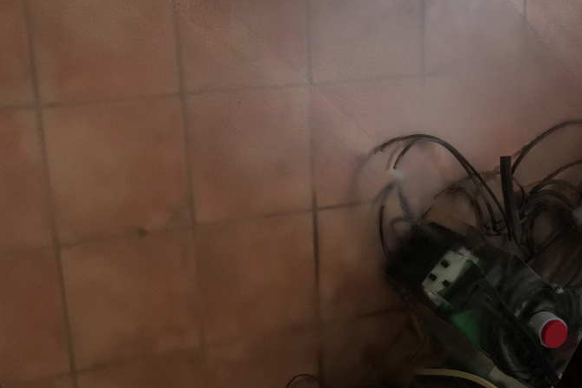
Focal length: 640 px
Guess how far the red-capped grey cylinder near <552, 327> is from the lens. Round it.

149 cm

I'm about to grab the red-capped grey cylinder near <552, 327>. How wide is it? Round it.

7 cm

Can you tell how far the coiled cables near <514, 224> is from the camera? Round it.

164 cm

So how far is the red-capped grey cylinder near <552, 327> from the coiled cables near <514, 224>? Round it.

28 cm

